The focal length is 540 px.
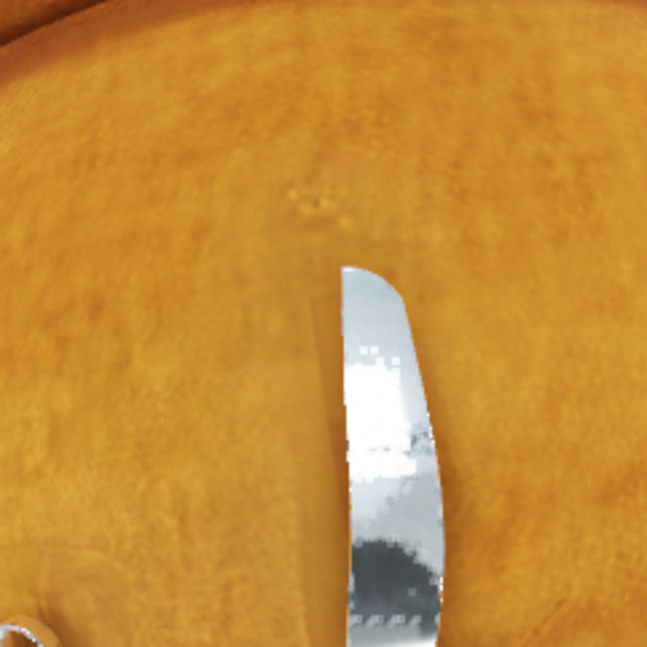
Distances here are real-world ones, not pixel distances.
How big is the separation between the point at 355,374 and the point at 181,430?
0.039 meters

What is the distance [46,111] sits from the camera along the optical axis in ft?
0.447

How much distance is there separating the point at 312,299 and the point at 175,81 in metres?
0.072

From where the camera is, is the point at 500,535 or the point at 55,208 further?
the point at 55,208

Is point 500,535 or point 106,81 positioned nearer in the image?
point 500,535

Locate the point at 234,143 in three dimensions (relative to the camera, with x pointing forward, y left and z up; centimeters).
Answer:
(12.4, 2.1, 4.3)

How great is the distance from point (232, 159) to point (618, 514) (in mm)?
118

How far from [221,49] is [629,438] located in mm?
138

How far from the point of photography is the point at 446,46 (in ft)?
0.417

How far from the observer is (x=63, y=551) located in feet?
0.359

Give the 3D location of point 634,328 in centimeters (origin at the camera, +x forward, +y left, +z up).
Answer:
(10.7, -6.9, 0.1)

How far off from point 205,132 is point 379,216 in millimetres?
48

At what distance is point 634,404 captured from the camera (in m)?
0.104

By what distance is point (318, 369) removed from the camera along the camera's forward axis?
11.1 cm

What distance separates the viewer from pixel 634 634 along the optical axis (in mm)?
94

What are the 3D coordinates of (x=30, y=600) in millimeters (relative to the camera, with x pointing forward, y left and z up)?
(108, 74, -64)

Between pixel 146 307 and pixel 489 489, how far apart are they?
0.084 metres

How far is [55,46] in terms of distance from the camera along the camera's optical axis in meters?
0.145

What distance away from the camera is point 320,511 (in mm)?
105

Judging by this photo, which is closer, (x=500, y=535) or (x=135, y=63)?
(x=500, y=535)

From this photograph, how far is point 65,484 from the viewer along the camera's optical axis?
112mm
